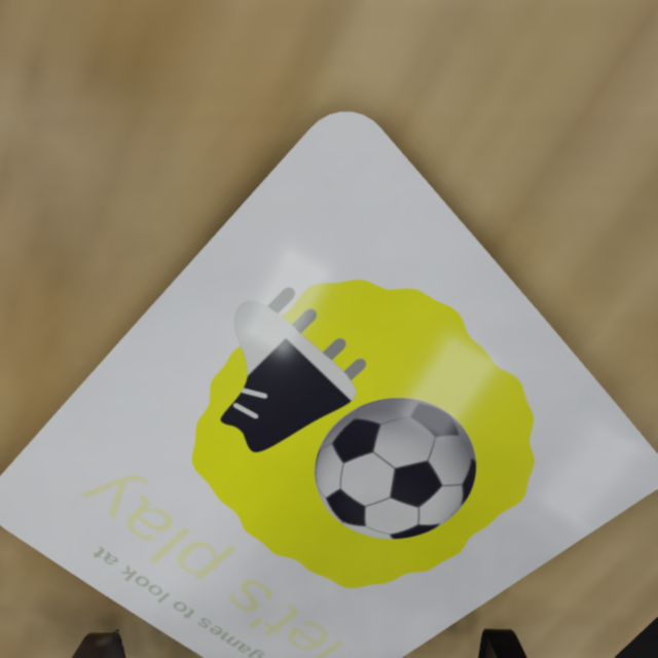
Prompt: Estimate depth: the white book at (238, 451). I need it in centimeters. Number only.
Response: 5.8

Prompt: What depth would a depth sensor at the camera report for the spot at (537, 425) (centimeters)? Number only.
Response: 5.7

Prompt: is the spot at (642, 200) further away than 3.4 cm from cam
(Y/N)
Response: Y

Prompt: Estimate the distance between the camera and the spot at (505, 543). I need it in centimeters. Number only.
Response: 6.3

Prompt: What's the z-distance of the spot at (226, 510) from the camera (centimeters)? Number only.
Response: 6.1

